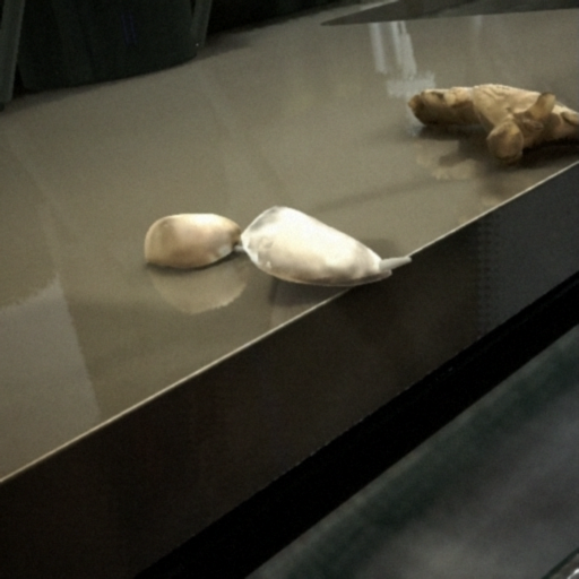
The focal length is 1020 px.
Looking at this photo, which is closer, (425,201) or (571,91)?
(425,201)

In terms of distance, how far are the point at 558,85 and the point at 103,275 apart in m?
0.269

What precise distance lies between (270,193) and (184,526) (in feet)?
0.562

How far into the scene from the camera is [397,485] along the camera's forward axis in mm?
317

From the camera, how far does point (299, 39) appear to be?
0.858 meters

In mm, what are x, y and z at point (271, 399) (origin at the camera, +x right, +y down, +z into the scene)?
(-4, 28, 261)

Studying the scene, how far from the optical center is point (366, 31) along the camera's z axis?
2.730 feet

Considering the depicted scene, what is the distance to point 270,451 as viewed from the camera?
0.864 ft

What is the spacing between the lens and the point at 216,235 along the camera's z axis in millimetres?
314

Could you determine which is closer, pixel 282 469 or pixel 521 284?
pixel 282 469

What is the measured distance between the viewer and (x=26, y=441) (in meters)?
0.222

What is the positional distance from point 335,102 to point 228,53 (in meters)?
0.316

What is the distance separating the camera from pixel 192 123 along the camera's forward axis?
558 millimetres

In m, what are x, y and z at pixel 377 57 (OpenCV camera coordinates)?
(0.058, -0.155, 0.683)

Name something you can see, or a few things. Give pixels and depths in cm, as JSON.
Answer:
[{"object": "tan ginger root", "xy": [501, 113], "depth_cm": 37.4}]

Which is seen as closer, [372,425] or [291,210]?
[291,210]

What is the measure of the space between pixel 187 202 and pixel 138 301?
0.106 m

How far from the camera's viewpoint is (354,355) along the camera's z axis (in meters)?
0.283
